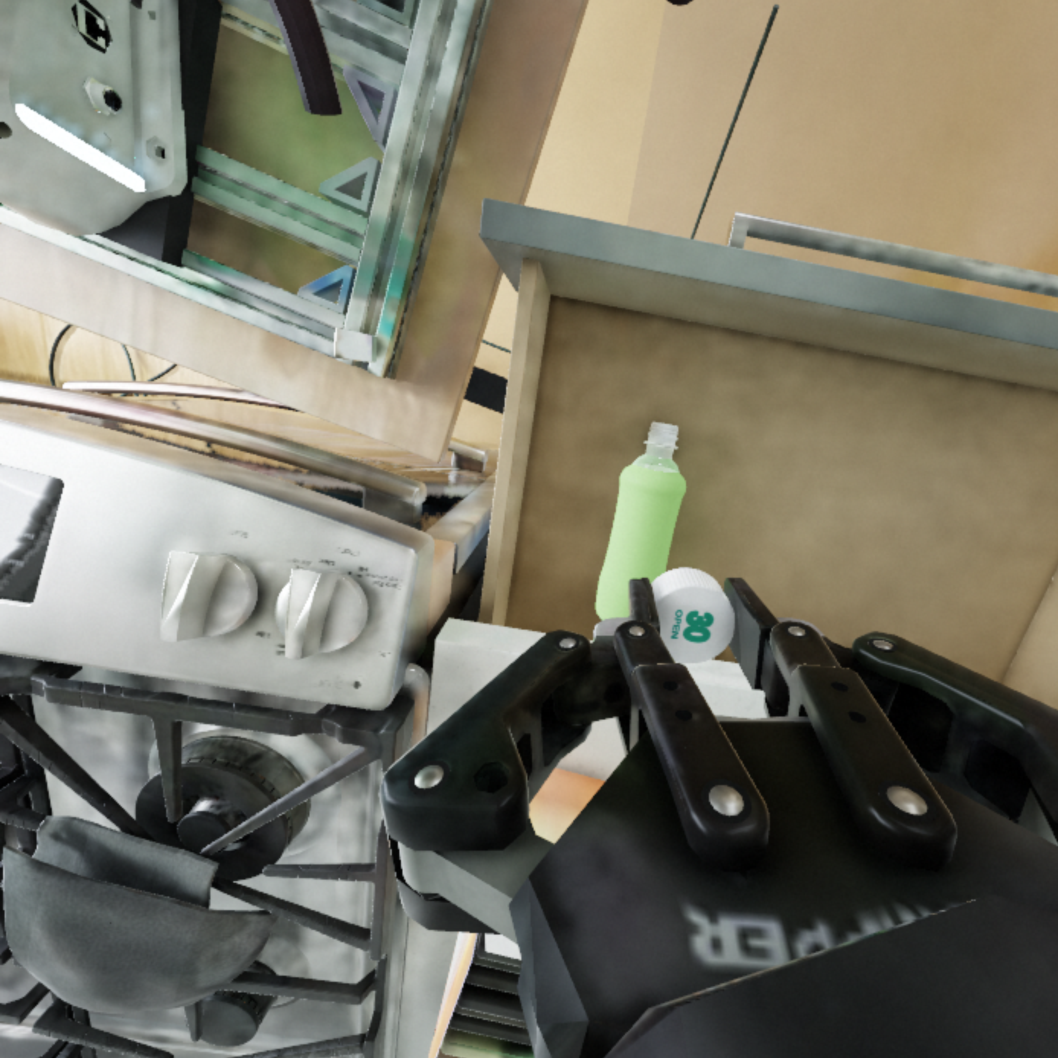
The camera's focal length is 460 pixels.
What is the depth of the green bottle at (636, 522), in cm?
44.5
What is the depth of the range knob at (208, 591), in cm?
29.8
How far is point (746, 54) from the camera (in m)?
0.953
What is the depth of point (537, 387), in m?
0.452
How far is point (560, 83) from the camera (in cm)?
36.9
